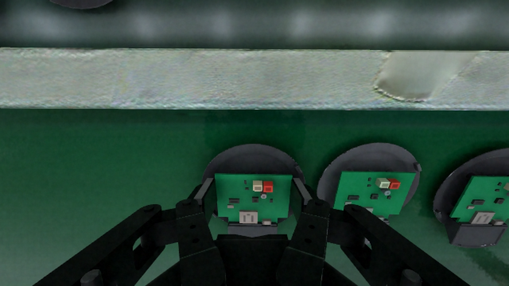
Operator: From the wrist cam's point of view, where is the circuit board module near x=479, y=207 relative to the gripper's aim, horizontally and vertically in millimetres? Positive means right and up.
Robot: [+201, -21]
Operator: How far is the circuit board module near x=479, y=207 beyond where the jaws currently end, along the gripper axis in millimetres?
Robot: 9
